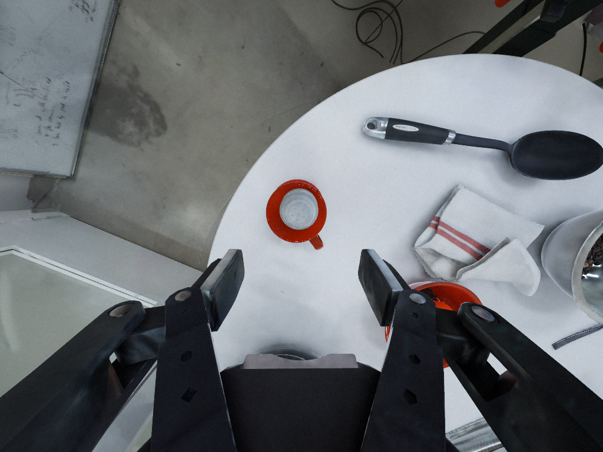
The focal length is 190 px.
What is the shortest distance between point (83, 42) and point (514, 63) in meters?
1.48

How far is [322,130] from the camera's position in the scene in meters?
0.30

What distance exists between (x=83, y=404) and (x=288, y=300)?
0.32 metres

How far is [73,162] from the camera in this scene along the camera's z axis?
38.04 inches

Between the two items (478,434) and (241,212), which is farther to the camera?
(478,434)

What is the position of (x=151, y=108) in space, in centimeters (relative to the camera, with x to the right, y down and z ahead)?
(-75.4, -59.1, 94.0)

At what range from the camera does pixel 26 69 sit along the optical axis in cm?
71.5

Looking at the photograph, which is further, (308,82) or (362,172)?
(308,82)

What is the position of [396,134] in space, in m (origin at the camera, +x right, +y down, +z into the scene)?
(0.141, -0.136, 0.278)

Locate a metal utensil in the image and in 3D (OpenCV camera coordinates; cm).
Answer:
(468, 429), at (37.2, 45.5, 41.7)

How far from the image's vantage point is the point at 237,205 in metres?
0.32

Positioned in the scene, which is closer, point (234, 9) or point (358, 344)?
point (358, 344)

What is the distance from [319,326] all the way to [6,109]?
1.38 m

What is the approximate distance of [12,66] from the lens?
68.6 centimetres

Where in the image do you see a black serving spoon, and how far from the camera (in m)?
(560, 156), 0.291 m

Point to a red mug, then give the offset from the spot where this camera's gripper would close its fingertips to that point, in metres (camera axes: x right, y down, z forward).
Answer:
(300, 233), offset (-0.002, -0.008, 0.121)

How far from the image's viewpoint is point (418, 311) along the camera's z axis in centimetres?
6.5

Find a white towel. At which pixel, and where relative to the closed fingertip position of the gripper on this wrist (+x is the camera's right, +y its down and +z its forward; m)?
[489,246], offset (0.299, 0.015, 0.174)

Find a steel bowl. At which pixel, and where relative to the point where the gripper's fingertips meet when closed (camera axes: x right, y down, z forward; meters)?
(556, 253), offset (0.409, 0.025, 0.176)

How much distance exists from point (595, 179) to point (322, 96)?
934 millimetres

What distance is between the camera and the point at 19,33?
66.9 centimetres

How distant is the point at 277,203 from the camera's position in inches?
9.32
